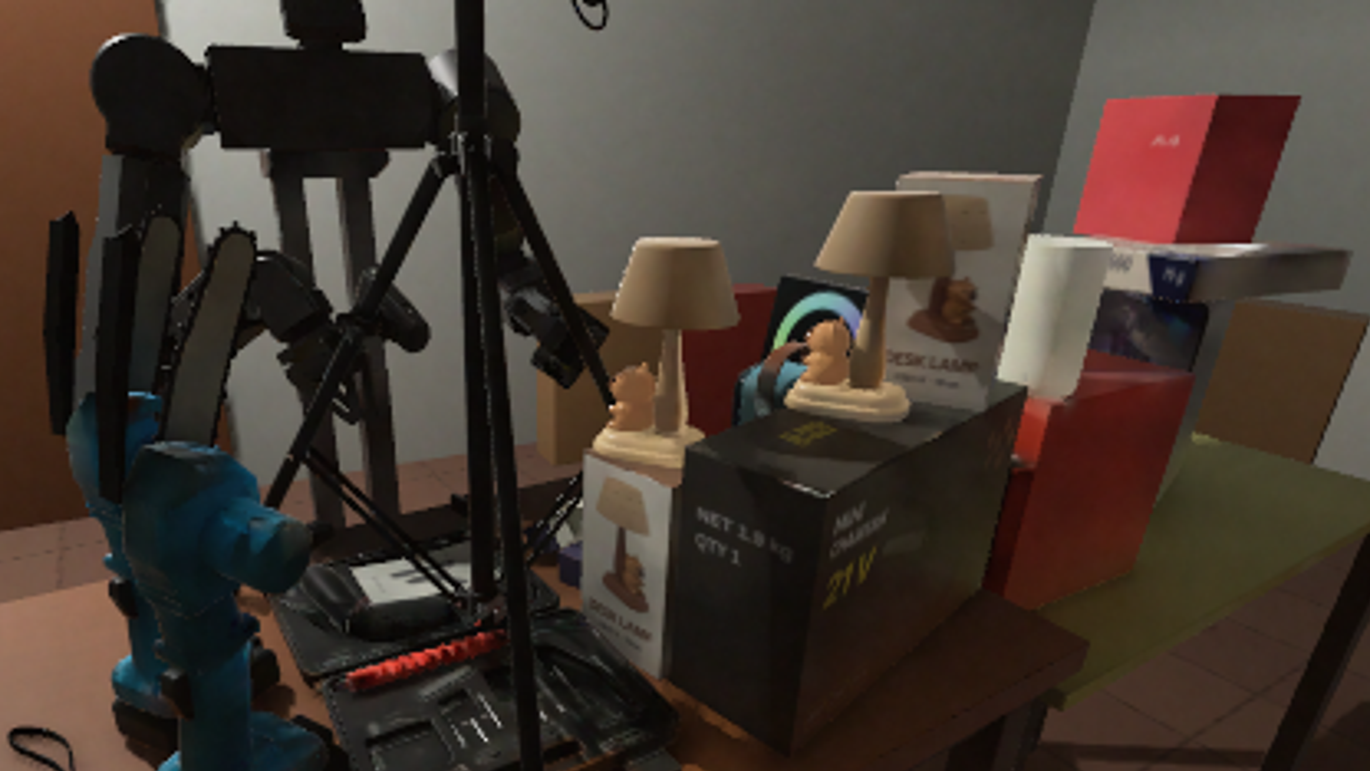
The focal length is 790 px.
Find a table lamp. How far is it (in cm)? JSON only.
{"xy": [884, 245], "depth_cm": 58.4}
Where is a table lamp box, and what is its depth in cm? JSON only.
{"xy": [630, 525], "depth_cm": 66.3}
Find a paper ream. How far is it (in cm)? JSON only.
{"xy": [1197, 265], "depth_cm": 95.0}
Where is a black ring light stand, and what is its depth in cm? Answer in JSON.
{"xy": [492, 387], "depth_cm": 51.8}
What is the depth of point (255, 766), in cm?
49.4
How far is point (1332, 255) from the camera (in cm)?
102.6
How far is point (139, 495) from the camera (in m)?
0.415
